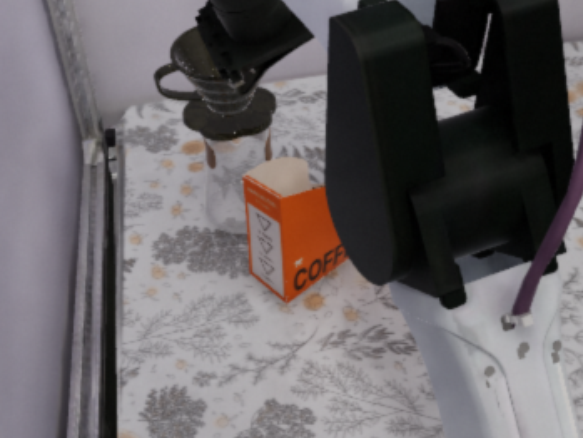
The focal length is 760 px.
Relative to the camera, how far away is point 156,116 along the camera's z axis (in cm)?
100.8

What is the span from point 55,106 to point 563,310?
58.7cm

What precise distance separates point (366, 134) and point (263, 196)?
386 millimetres

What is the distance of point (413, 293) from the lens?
1.191 ft

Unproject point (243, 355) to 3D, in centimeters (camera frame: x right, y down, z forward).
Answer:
(-4.7, 12.6, 72.6)

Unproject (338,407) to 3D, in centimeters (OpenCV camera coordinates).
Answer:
(3.7, 16.0, 68.8)

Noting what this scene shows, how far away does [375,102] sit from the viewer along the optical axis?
30.7 cm

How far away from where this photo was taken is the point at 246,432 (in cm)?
67.0

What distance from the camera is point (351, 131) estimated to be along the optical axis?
32.8 centimetres

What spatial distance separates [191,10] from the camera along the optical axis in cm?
94.9

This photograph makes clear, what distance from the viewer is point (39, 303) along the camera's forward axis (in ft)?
2.32

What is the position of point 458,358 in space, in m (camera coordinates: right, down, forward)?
(0.071, 0.060, 0.358)

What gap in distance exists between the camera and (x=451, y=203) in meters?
0.34

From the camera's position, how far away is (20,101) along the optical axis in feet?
2.33
